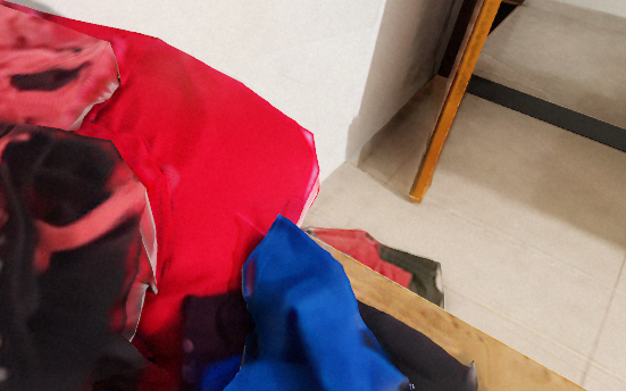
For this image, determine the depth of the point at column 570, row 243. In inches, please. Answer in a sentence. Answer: The z-distance from the camera to the point at column 570, row 243 is 60.1 inches.
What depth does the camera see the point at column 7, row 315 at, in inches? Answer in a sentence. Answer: The estimated depth of the point at column 7, row 315 from the camera is 7.1 inches.
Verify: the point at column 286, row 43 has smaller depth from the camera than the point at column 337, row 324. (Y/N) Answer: N
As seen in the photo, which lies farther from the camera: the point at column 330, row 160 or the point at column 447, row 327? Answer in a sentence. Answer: Between the point at column 330, row 160 and the point at column 447, row 327, the more distant from the lens is the point at column 330, row 160.
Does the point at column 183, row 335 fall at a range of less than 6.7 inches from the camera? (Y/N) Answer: N
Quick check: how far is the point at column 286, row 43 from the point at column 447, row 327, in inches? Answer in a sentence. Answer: The direct distance between the point at column 286, row 43 and the point at column 447, row 327 works out to 30.9 inches.
